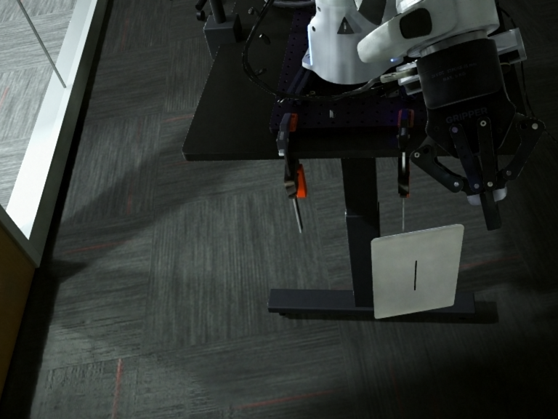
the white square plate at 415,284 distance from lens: 51cm
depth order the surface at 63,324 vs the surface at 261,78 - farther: The surface at 63,324
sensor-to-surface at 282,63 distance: 114cm
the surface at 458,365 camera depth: 154cm
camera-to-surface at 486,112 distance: 51cm
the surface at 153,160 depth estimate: 236cm
